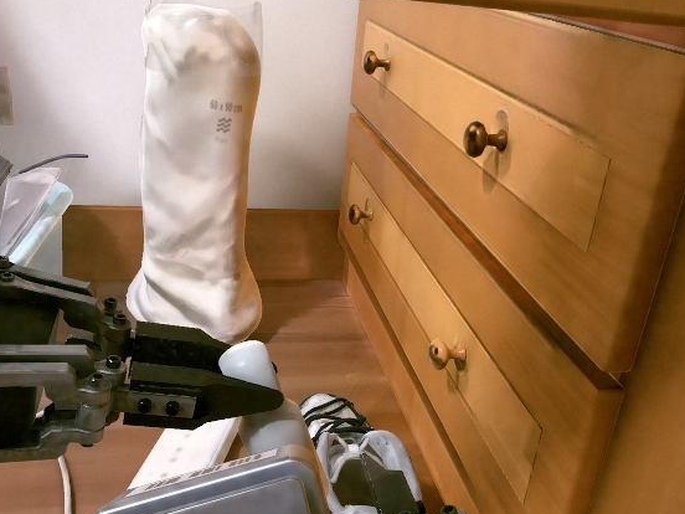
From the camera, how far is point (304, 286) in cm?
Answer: 122.2 cm
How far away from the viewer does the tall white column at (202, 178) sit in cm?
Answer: 90.0 cm
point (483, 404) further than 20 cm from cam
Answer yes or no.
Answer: yes
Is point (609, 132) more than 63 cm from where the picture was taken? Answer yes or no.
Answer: no
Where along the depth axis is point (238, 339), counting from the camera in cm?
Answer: 98.3 cm
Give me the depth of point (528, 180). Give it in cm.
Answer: 53.1 cm
